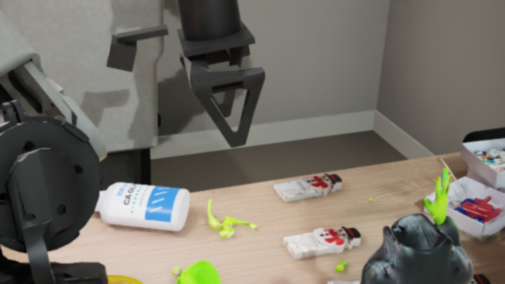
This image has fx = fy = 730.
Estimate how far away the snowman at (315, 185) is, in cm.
88.3
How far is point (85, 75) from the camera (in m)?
0.864
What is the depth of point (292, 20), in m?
2.503
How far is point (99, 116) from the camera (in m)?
0.892
